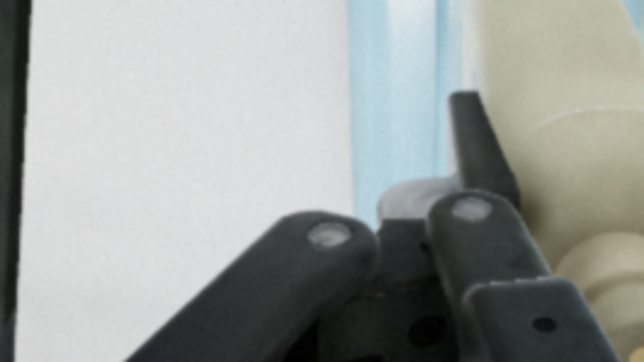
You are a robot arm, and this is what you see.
camera depth of point x=139, y=163: 37.2 centimetres
depth offset point x=8, y=112 relative to point x=603, y=71: 73.5 centimetres
greater camera distance (point x=346, y=241, point x=314, y=183): Point x=314, y=183
point x=324, y=129 observed depth: 36.1 centimetres
depth at point x=443, y=163: 25.1 centimetres
direct distance point x=443, y=163–point x=314, y=183: 12.6 centimetres
